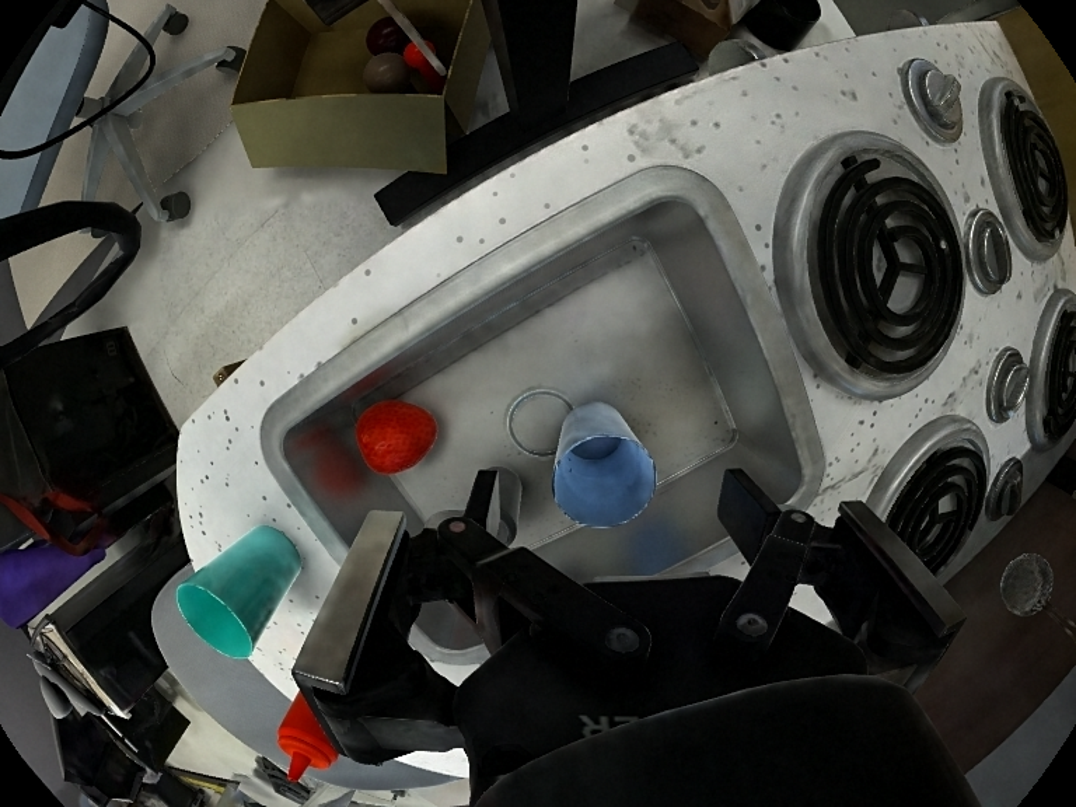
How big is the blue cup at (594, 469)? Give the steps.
True size ≈ 4.6 cm
Edge pixels: (555, 499), (637, 438)
Apparent size = sqrt((637 - 555)^2 + (499 - 438)^2) = 102 px
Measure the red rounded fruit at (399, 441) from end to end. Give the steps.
True size ≈ 4.0 cm
Edge pixels: (386, 401), (409, 469)
Apparent size = sqrt((409 - 386)^2 + (469 - 401)^2) = 72 px
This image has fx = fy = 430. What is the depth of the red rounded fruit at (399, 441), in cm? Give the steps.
Depth = focal length * true size / apparent size = 430 * 4.0 / 72 = 23.9 cm
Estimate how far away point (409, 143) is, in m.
0.545
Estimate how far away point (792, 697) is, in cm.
3.2
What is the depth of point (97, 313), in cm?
71.9
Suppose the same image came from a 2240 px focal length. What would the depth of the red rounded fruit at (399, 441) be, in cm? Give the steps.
Depth = focal length * true size / apparent size = 2240 * 4.0 / 72 = 124.4 cm
